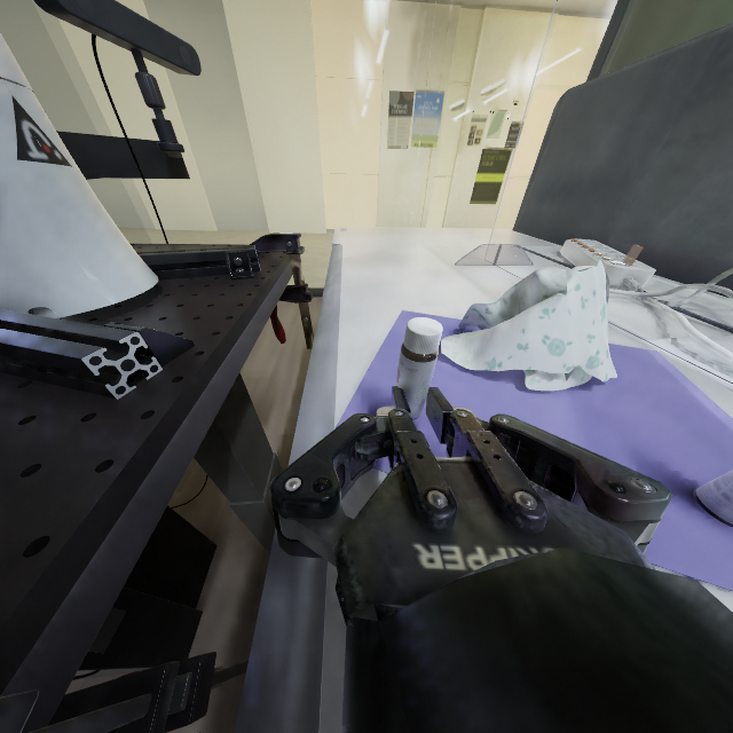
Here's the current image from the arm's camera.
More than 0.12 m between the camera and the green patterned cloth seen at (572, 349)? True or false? True
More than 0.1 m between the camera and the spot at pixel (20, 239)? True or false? True
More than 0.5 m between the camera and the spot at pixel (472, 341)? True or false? False
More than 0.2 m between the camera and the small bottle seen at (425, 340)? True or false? False
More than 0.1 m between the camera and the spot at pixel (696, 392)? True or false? True
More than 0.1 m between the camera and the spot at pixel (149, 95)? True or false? True
